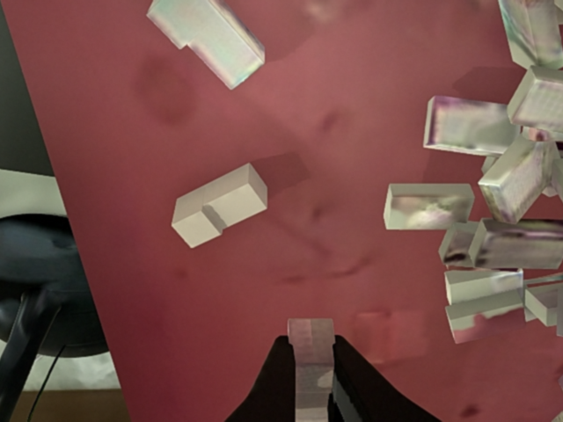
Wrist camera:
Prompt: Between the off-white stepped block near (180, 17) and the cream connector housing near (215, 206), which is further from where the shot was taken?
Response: The cream connector housing

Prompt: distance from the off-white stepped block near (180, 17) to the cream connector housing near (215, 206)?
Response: About 4.9 cm

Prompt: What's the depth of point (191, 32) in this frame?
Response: About 11.9 cm

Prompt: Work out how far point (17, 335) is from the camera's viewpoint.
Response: About 99.8 cm

